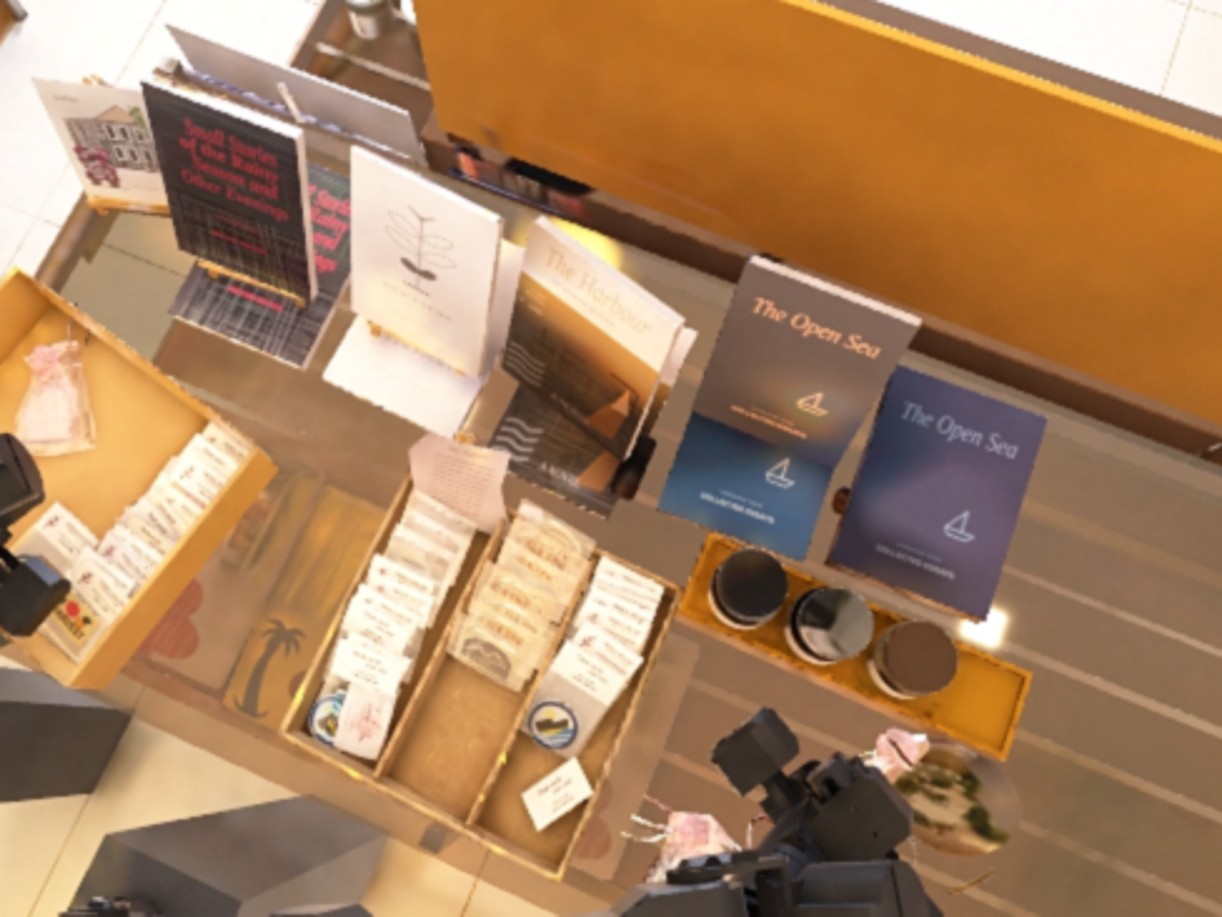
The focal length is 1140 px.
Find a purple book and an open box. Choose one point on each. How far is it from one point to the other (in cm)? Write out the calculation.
Purple book: at (935, 514), depth ≈ 103.9 cm
Open box: at (126, 429), depth ≈ 111.8 cm
Gap across the image ≈ 76.6 cm
Depth gap = 111.8 − 103.9 = 7.9 cm
Straight-line distance = √(gap across the image² + depth gap²) = √(76.6² + 7.9²) = 77.0 cm
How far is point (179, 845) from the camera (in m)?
1.099
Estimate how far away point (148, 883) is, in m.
1.009
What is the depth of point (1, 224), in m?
2.104
